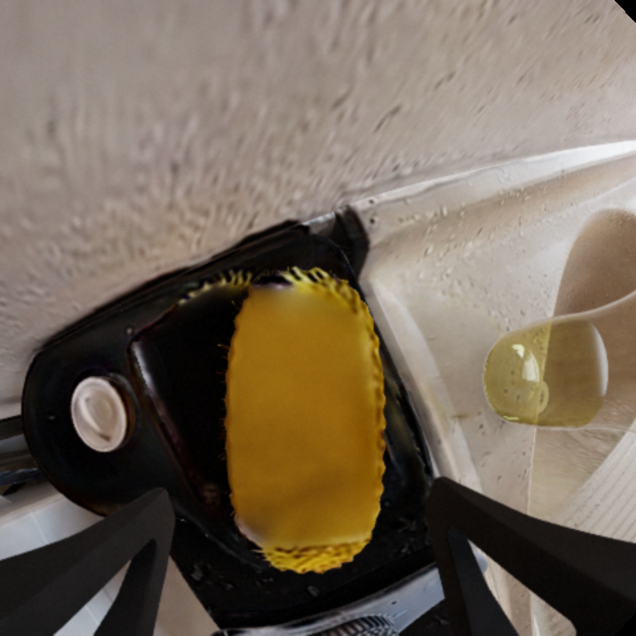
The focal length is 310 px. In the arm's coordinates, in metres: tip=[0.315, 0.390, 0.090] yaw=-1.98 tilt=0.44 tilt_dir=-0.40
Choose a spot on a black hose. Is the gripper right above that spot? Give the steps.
Black hose: pixel (1, 432)
Going straight down, the gripper lands at: (299, 480)
Gap right in the image ≈ -0.221 m
Gap up in the image ≈ -0.020 m (measured parallel to the ground, though from here the point appears above the landing spot)
Image right, in the arm's axes = (cos(yaw), sin(yaw)) = (cos(-1.98), sin(-1.98)) = (-0.398, -0.917)
Image up, in the arm's axes = (-sin(yaw), cos(yaw)) = (0.917, -0.398)
Move = gap right × image right + gap up × image up = -0.221 × (-0.398, -0.917) + (-0.020) × (0.917, -0.398) = (0.070, 0.211) m
Target = tip + move = (0.315, 0.390) + (0.070, 0.211) = (0.385, 0.601) m
Distance to move = √(0.070² + 0.211²) = 0.222 m
Lined up (within 0.02 m)? 0.222 ≥ 0.02, so no
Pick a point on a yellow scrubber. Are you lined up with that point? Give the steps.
Yellow scrubber: pixel (321, 331)
Going straight down, the gripper lands at: (299, 480)
Gap right in the image ≈ 0.008 m
Gap up in the image ≈ 0.052 m
Image right, in the arm's axes = (cos(yaw), sin(yaw)) = (cos(-1.98), sin(-1.98)) = (-0.398, -0.917)
Image up, in the arm's axes = (-sin(yaw), cos(yaw)) = (0.917, -0.398)
Move = gap right × image right + gap up × image up = 0.008 × (-0.398, -0.917) + 0.052 × (0.917, -0.398) = (0.044, -0.028) m
Target = tip + move = (0.315, 0.390) + (0.044, -0.028) = (0.359, 0.362) m
Distance to move = √(0.044² + (-0.028)²) = 0.052 m
Lined up (within 0.02 m)? 0.052 ≥ 0.02, so no
